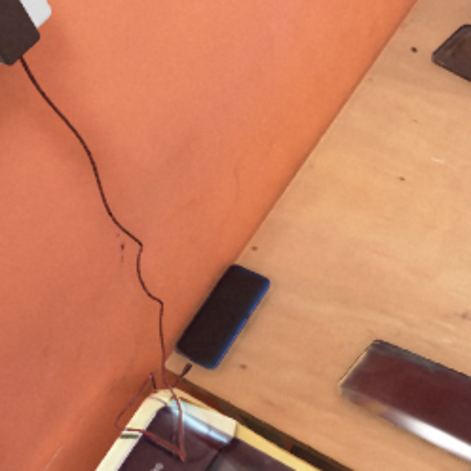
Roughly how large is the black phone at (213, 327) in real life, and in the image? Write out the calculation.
Actual size ≈ 16.4 cm
Edges: (192, 360), (252, 270)
Size in the image = √((252 − 192)² + (360 − 270)²) = 108 px
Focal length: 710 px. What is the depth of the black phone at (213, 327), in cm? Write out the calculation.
Depth = focal length × actual size / size in the image = 710 × 16.4 / 108 = 107.8 cm
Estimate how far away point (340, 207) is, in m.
1.167
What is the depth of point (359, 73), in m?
1.326
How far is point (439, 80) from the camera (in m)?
1.303
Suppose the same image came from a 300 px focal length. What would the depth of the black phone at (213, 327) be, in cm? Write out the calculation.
Depth = focal length × actual size / size in the image = 300 × 16.4 / 108 = 45.6 cm
